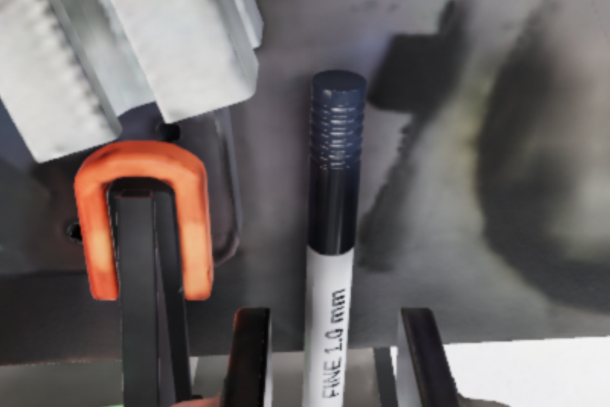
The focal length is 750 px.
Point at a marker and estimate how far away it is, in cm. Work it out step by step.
Pixel: (322, 313)
Opposite edges: (305, 341), (346, 342)
Size in the image = sqrt((346 - 305)^2 + (342 - 341)^2) = 41 px
Actual size ≈ 1.1 cm
Depth = focal length * actual size / size in the image = 750 * 1.1 / 41 = 20.1 cm
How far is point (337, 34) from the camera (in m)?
0.172
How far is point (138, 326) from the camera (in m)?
0.163
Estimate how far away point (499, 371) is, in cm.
116.8
